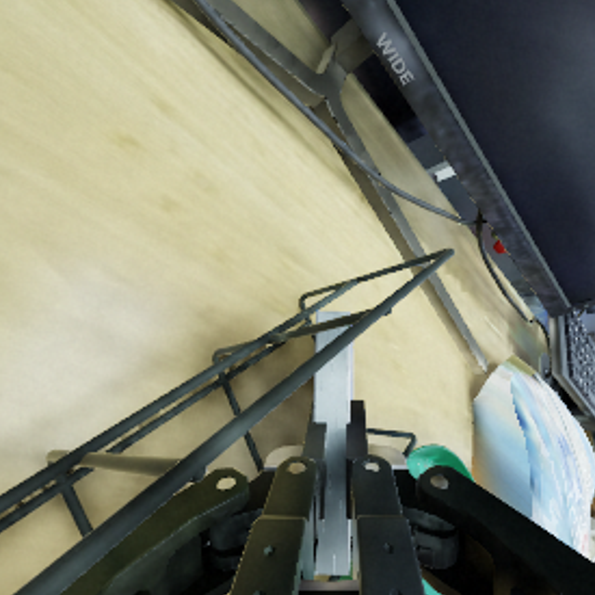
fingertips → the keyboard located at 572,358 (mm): 440
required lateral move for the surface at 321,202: left
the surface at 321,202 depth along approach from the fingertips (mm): 132
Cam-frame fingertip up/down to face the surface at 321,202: up
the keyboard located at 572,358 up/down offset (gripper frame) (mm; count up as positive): -93
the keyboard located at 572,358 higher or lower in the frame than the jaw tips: higher
